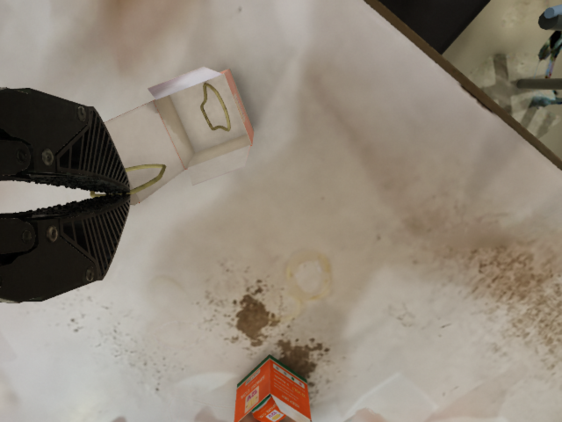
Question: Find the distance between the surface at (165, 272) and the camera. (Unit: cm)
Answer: 36.7 cm

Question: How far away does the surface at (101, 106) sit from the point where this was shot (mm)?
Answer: 314 mm

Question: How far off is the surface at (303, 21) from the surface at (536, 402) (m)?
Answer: 0.430 m

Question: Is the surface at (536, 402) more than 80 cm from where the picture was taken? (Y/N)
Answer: N

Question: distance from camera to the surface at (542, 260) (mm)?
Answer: 374 mm

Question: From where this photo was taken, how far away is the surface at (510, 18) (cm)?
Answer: 110.6 cm

